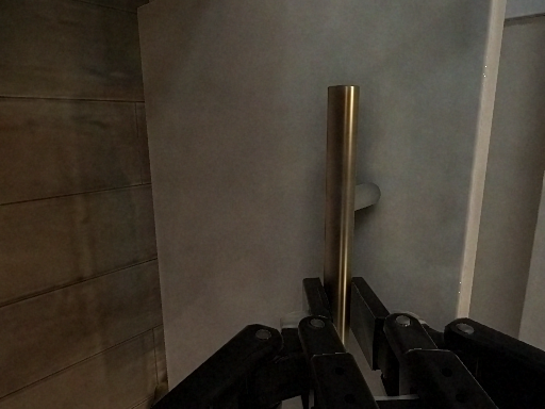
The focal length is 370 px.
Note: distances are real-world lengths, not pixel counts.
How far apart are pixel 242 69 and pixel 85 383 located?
37.34 inches

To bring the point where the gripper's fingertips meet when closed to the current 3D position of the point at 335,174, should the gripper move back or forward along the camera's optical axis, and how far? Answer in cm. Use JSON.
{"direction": "back", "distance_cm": 2.6}

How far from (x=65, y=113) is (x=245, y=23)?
0.709 meters

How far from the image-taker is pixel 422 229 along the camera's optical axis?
15.5 cm

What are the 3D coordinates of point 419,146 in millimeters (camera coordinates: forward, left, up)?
(150, -60, 24)

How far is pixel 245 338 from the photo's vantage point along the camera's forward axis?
114 mm

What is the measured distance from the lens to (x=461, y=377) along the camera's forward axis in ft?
0.296

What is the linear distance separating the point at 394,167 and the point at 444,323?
69mm

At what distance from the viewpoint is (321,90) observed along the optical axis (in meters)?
0.177

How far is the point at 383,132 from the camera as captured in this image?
0.159 meters

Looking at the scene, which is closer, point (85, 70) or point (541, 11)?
point (541, 11)

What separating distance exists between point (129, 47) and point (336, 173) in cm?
86.4

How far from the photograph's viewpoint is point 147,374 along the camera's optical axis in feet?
3.326

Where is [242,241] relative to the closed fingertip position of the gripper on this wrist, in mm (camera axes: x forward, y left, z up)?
(68, 47, 19)

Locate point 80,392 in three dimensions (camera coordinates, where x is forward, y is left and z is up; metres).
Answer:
(0.879, 0.457, -0.447)

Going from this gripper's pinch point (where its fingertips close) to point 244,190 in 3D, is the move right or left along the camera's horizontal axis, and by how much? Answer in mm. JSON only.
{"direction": "left", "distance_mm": 45}

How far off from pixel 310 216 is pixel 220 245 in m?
0.082

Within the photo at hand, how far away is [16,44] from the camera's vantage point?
69.1cm

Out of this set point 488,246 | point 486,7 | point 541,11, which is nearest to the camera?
point 486,7

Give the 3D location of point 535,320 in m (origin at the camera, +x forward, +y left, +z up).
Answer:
(0.269, -0.192, -0.084)

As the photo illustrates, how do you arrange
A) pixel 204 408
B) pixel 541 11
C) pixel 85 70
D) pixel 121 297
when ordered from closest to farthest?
1. pixel 204 408
2. pixel 541 11
3. pixel 85 70
4. pixel 121 297

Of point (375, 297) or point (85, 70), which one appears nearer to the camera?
point (375, 297)

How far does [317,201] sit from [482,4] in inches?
4.10

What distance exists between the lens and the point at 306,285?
0.157m

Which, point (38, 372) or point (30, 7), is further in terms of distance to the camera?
point (38, 372)

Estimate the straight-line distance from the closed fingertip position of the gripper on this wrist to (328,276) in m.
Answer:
0.020

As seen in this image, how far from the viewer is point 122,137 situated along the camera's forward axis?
2.848 ft
